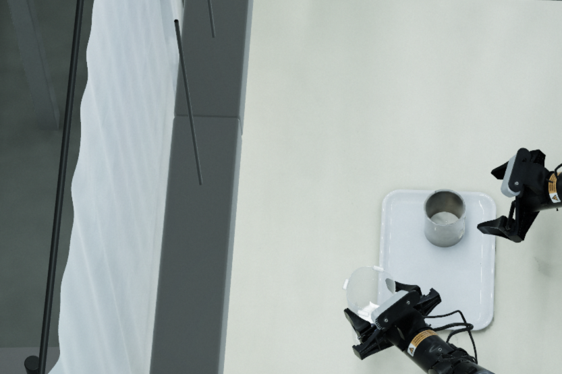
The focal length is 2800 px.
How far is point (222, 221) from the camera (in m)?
2.733
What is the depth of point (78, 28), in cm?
382.9
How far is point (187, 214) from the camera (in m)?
2.737
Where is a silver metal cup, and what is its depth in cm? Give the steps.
Pixel: (442, 231)
Endpoints: (444, 188), (444, 247)
Apparent span = 247 − 188 = 59 px
Actual span ≈ 10.3 cm
Distance = focal length × actual span ÷ apparent span = 2800 × 10.3 ÷ 59 = 488.8 cm
